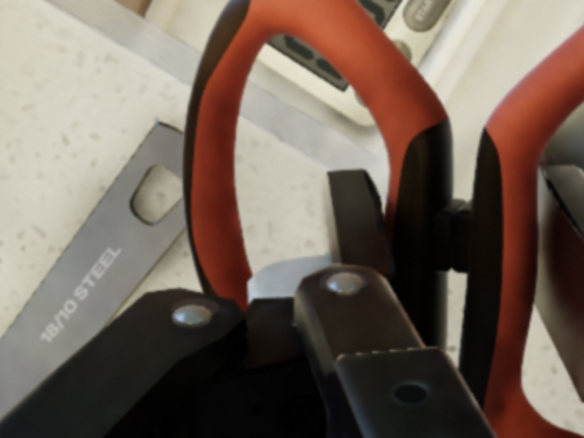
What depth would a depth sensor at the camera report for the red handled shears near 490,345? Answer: Roughly 15.6 cm from the viewpoint.
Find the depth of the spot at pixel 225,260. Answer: That's 17.5 cm.
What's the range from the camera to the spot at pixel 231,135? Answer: Somewhere near 17.3 cm.
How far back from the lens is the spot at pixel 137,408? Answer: About 10.3 cm.
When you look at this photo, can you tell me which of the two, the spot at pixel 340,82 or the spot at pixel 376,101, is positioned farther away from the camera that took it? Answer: Farther: the spot at pixel 340,82
